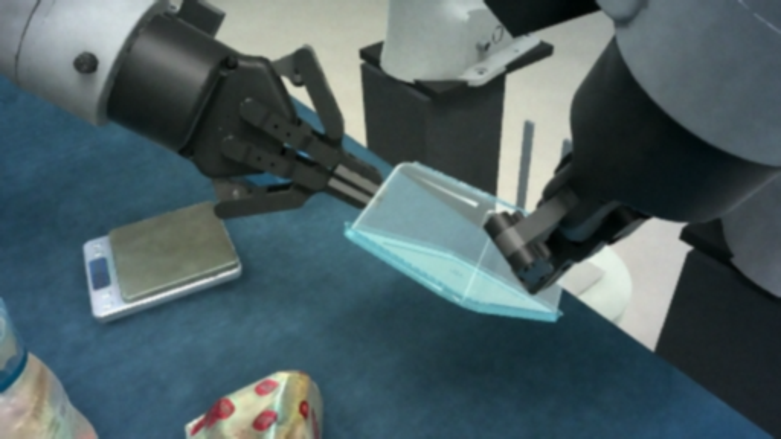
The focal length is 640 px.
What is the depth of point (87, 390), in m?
0.465
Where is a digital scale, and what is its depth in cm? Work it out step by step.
Position in the image: (165, 243)
Edge pixels: (87, 283), (228, 235)
Apparent span = sqrt((228 - 87)^2 + (283 - 235)^2) = 149 px
Actual span ≈ 12.2 cm
Distance from the camera = focal length * actual span / apparent span = 640 * 12.2 / 149 = 52.4 cm
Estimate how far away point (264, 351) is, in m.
0.487
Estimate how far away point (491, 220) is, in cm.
26.1
